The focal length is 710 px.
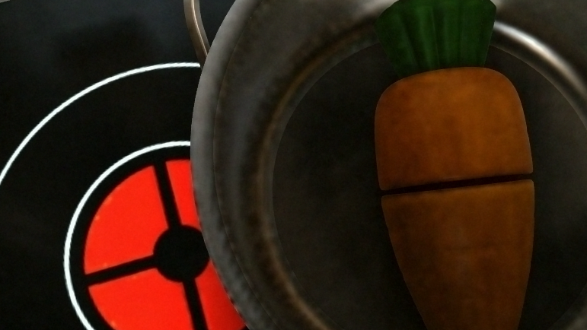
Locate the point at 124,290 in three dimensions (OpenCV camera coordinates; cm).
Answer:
(-4.5, 3.3, 18.9)

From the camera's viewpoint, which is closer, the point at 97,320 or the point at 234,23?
the point at 234,23

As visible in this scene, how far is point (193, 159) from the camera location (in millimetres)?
142

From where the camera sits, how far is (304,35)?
19.3cm

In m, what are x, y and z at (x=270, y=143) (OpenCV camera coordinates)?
(-0.006, -0.006, 0.197)

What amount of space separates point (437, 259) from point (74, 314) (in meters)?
0.096

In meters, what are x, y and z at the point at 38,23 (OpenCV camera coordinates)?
(-0.074, -0.041, 0.205)

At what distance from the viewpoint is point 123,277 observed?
189 mm

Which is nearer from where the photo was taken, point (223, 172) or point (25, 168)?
point (223, 172)

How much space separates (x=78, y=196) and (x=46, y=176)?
1.1 centimetres

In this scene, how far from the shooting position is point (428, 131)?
0.517 feet

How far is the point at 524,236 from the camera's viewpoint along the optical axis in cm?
16.0

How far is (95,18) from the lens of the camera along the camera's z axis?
0.206 metres

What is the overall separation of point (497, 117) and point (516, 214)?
0.88 inches

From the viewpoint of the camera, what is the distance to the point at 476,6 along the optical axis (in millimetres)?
163

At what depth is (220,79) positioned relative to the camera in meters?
0.147

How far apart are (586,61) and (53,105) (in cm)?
15.0

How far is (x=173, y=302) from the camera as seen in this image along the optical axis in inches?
7.40

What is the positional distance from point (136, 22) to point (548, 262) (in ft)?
0.438

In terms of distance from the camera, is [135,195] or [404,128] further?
[135,195]

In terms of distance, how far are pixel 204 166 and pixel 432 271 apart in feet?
0.189
